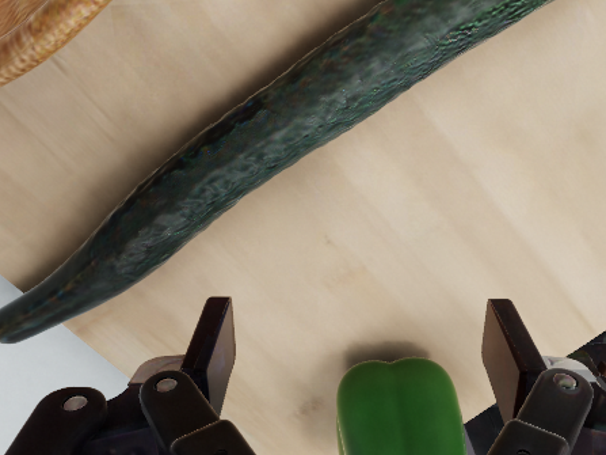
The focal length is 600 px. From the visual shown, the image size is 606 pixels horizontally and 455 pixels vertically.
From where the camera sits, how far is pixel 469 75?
0.27 metres

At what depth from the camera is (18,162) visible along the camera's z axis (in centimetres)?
29.2

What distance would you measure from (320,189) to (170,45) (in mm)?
94

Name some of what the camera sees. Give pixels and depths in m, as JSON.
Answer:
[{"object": "dark green cucumber", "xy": [370, 46], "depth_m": 0.234}]

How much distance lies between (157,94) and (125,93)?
0.01m

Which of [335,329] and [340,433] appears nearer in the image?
[340,433]

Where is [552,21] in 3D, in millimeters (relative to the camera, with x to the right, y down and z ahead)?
(112, -92, 261)

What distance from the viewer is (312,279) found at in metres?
0.31

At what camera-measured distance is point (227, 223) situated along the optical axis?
302mm

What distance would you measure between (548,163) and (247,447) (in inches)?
9.05

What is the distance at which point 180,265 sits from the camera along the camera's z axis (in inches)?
12.26

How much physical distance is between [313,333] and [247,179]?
0.352 ft

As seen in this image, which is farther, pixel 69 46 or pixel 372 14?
pixel 69 46

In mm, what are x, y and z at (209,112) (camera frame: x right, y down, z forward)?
(-43, -53, 281)

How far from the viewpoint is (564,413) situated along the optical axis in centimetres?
12.1

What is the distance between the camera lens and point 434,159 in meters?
0.29

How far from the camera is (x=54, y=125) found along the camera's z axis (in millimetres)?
284

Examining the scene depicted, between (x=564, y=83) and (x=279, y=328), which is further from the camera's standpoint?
(x=279, y=328)
